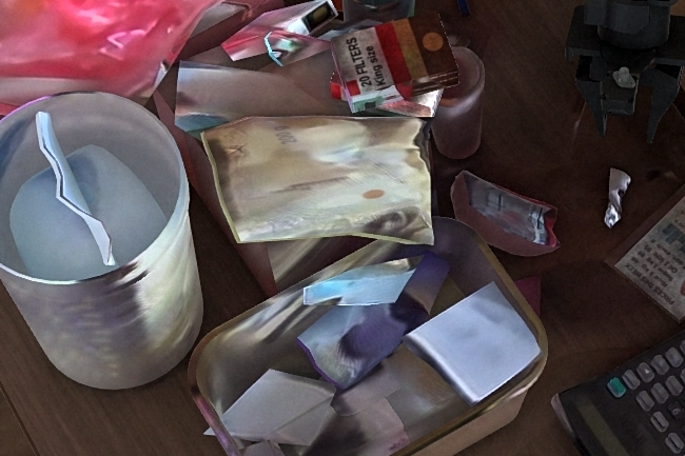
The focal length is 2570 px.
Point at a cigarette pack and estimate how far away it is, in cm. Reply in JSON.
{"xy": [424, 51], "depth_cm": 201.8}
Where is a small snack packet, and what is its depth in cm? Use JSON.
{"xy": [490, 218], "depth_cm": 210.1}
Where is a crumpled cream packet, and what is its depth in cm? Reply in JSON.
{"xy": [371, 154], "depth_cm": 200.8}
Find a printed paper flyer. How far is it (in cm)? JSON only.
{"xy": [681, 276], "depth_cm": 212.4}
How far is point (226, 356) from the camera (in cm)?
200.9
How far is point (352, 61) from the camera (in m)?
2.013
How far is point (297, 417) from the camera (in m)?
1.984
